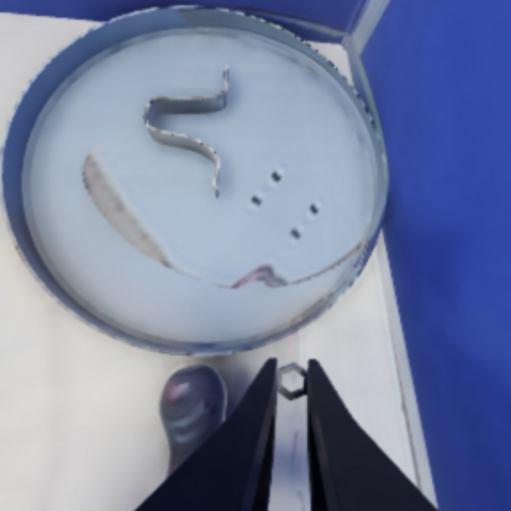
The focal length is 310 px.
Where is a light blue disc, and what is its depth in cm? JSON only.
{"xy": [86, 231], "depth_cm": 15.7}
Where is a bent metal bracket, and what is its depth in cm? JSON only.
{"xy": [150, 115], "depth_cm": 16.8}
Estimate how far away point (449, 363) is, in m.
0.15
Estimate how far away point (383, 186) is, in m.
0.18
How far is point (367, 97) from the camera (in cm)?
19.8
